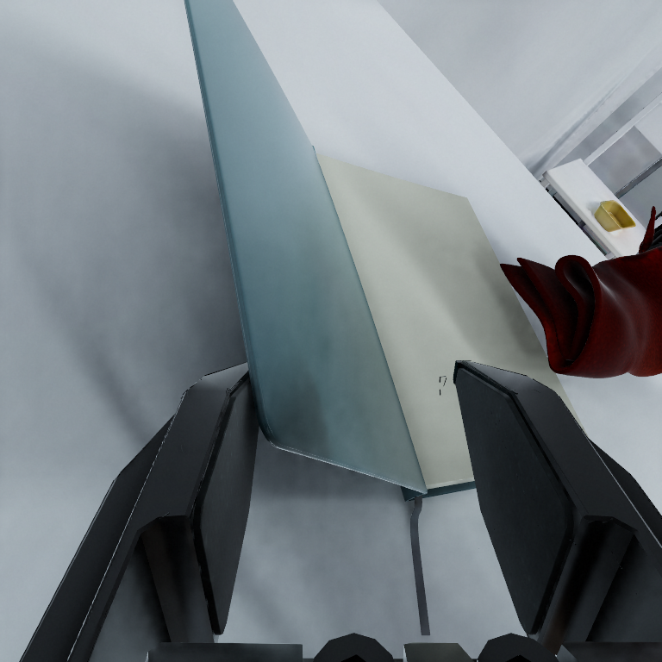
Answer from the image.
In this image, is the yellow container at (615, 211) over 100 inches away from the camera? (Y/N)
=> N.
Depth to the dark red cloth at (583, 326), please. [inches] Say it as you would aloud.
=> Eleven inches.
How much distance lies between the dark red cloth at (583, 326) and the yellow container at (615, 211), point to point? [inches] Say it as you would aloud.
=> Sixty-five inches.
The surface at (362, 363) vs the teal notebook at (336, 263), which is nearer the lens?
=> The surface at (362, 363).
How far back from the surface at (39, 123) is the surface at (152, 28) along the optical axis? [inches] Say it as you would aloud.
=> Three inches.
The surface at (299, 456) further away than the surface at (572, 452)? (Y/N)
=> Y.
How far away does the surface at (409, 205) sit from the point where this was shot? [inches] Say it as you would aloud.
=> Thirteen inches.
